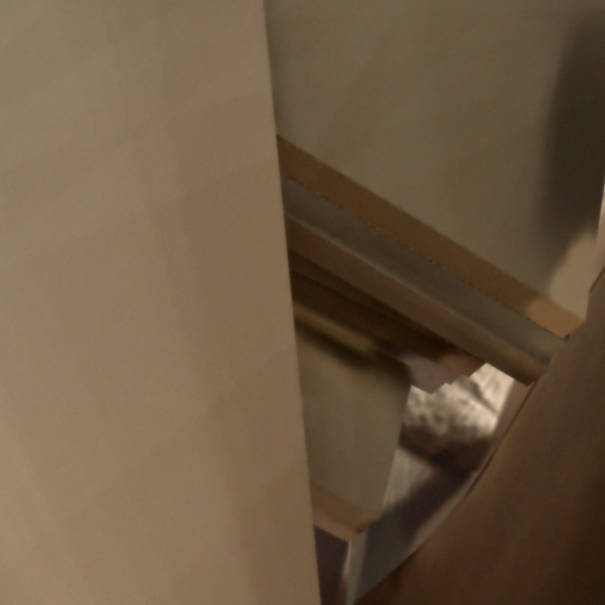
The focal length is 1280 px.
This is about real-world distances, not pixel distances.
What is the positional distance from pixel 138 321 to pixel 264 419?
35 mm

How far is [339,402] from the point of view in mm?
389

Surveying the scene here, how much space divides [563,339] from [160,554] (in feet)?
0.507

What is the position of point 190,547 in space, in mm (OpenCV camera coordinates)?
(-22, 48, 249)

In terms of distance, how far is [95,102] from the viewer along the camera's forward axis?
0.829 ft

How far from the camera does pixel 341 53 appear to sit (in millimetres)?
357

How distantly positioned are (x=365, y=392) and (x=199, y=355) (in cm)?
14.5

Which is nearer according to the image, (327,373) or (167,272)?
(167,272)

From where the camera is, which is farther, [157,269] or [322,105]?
[322,105]

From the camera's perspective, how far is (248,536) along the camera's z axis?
0.258 meters

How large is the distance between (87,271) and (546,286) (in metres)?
0.149

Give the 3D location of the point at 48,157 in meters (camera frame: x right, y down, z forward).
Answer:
(-0.049, -0.028, 0.244)

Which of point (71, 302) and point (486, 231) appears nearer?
point (71, 302)

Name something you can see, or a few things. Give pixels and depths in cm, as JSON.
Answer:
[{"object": "wooden board", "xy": [520, 361], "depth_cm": 36.3}]

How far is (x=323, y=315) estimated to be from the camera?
0.384 metres

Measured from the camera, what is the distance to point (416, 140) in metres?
0.353

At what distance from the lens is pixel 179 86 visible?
26.6 cm

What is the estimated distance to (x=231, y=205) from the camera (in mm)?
269
